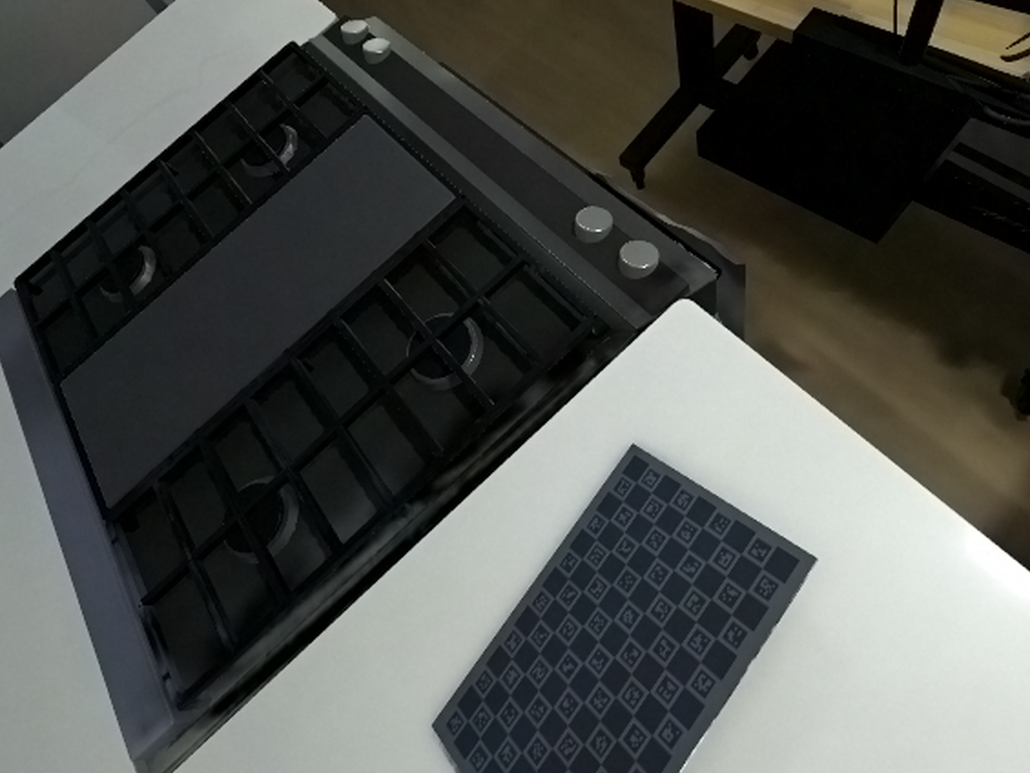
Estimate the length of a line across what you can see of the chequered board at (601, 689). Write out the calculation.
True size ≈ 18.8 cm
Edges: (502, 625), (696, 750)
Apparent size = √((696 − 502)² + (750 − 625)²) = 231 px
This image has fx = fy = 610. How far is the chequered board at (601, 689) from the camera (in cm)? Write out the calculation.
Depth = focal length × true size / apparent size = 610 × 18.8 / 231 = 49.6 cm
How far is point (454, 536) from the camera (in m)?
0.588
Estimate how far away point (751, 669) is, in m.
0.478
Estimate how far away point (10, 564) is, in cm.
73.3
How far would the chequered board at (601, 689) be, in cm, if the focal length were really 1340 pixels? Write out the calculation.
Depth = focal length × true size / apparent size = 1340 × 18.8 / 231 = 109.1 cm
